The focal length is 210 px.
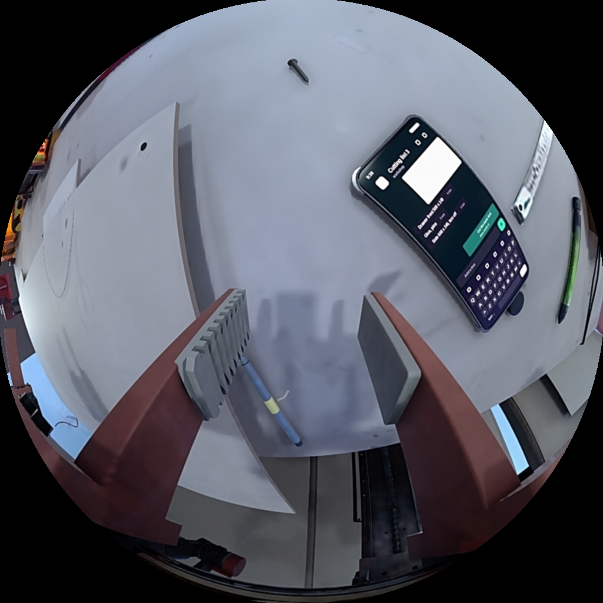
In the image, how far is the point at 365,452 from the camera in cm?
42.8

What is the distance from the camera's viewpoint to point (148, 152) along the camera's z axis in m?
0.090

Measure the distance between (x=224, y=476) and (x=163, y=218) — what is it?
26.8 cm

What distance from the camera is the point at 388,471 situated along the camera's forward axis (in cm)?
34.4

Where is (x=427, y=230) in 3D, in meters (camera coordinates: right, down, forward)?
(0.078, -0.044, 0.108)

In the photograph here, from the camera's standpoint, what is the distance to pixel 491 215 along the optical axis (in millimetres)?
95

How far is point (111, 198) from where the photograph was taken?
10.2 centimetres

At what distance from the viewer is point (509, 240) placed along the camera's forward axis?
0.097m

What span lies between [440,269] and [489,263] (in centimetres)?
4.7

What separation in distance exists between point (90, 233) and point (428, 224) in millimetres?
271

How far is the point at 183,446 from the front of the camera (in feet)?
0.104

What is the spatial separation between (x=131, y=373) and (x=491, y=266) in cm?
31.7

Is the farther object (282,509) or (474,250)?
(282,509)

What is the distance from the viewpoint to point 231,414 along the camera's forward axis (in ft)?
0.434

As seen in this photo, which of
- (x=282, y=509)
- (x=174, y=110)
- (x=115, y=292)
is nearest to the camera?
(x=174, y=110)

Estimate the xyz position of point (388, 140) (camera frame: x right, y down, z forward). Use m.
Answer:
(0.053, -0.098, 0.093)

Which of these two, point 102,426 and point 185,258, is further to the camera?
point 185,258
